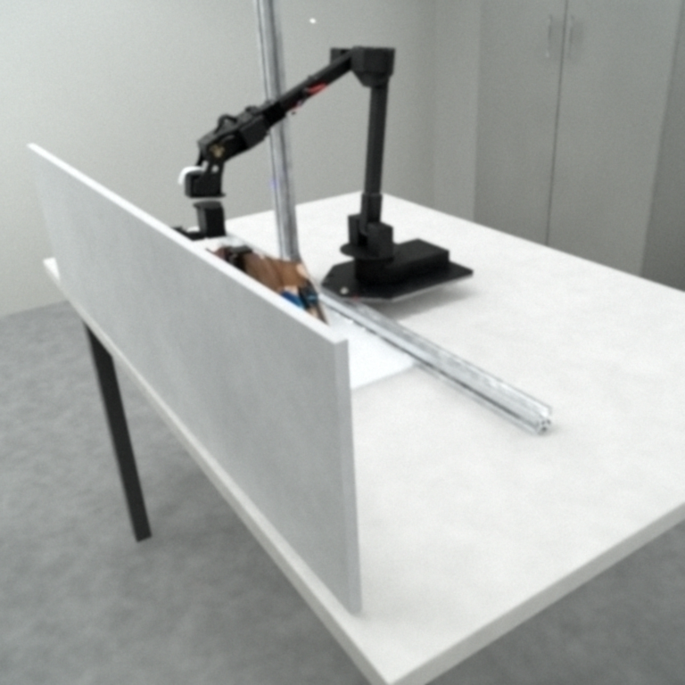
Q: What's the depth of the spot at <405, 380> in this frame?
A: 0.96 meters.
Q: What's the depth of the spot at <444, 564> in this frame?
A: 0.65 meters.
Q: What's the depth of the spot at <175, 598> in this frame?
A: 1.60 meters.
